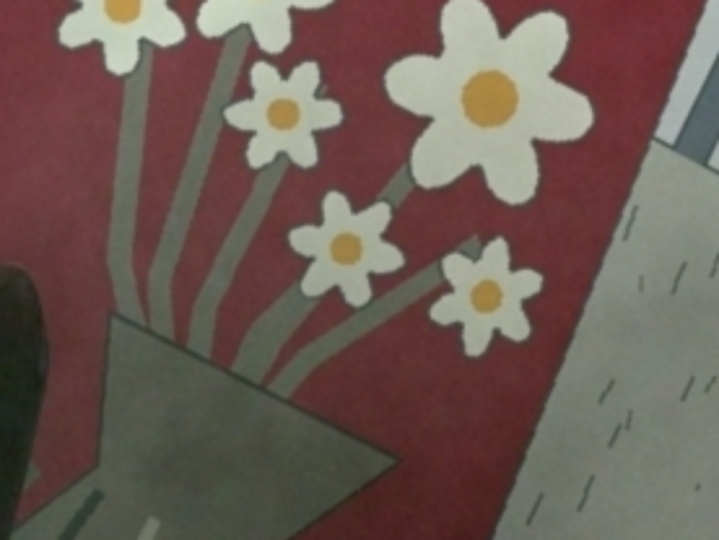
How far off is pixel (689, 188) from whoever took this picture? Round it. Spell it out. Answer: eighteen centimetres
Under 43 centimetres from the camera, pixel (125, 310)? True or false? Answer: true
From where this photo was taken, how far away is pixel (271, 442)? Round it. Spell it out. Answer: eighteen centimetres
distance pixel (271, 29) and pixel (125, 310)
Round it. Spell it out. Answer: three centimetres
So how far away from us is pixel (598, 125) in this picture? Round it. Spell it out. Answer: eighteen centimetres
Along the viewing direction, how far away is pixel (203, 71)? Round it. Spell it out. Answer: eighteen centimetres
